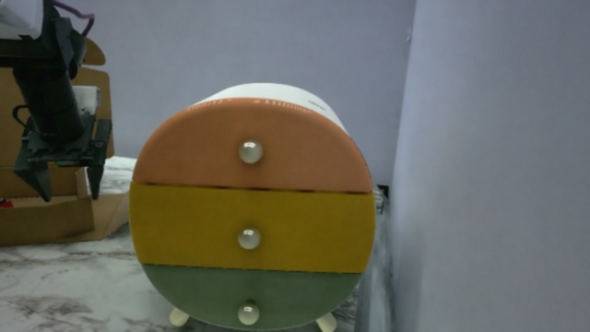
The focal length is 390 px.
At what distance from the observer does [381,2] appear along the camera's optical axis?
2.499 ft

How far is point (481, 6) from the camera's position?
23.5 cm

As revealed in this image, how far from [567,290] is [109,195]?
30.31 inches

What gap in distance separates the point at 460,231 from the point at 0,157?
0.778 metres

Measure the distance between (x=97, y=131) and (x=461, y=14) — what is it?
20.77 inches

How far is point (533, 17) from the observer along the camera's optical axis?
5.96 inches

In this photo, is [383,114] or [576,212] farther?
[383,114]

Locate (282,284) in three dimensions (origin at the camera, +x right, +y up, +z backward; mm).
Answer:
(-12, -117, -380)

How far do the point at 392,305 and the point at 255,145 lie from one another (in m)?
0.351

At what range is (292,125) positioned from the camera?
333 millimetres

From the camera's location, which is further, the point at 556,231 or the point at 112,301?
the point at 112,301

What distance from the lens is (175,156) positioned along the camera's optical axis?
0.343 meters

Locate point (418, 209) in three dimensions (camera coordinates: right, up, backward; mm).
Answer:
(131, -46, -408)

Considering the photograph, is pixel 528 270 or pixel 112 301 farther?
pixel 112 301

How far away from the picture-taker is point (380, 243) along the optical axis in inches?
27.70

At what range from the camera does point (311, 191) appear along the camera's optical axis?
1.156 ft

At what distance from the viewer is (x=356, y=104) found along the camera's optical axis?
83.4 centimetres
